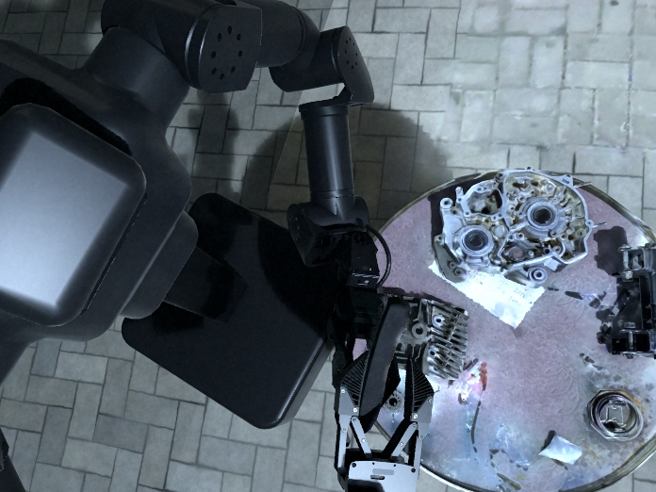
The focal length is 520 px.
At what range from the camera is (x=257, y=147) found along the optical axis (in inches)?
81.31

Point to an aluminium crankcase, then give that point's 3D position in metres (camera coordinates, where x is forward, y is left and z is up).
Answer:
(507, 211), at (0.950, -0.313, 0.060)

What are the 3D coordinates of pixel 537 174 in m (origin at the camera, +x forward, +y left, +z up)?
(0.940, -0.360, 0.122)

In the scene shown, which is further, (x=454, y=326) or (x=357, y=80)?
(x=454, y=326)

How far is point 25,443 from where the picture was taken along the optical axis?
190.0 centimetres

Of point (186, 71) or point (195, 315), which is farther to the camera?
point (195, 315)

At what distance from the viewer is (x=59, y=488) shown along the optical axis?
1843mm

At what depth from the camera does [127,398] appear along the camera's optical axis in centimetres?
189.5

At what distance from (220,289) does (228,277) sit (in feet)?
0.14

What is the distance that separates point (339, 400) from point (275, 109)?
66.10 inches

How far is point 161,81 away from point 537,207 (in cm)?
68.0

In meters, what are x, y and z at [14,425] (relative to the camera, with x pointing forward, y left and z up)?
(1.923, 1.232, -0.704)

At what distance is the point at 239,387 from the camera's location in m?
1.54

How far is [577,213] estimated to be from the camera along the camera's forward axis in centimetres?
92.6

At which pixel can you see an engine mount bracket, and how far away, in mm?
[655,299], 861 mm

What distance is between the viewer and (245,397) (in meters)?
1.53

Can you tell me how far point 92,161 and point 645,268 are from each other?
844mm

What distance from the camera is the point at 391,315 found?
0.60 meters

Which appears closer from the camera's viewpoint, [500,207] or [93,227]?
[93,227]
